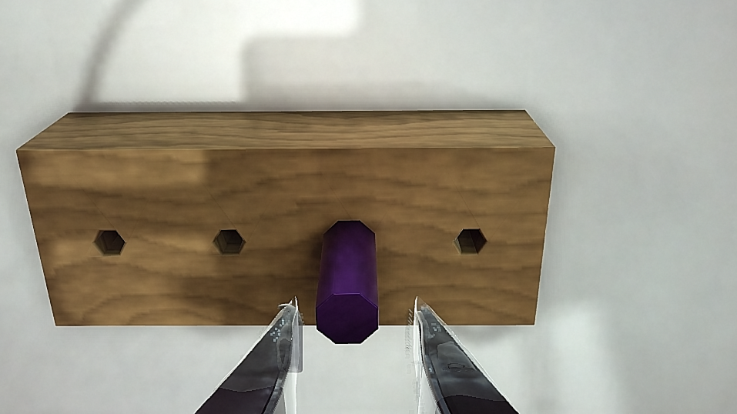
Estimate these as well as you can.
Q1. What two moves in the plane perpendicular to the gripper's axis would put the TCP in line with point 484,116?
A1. 3.0 centimeters to the right / 2.9 centimeters up

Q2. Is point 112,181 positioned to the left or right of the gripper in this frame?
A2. Left

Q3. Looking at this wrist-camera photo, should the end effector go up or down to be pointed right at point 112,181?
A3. Up

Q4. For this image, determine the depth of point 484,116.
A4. 14.0 centimeters

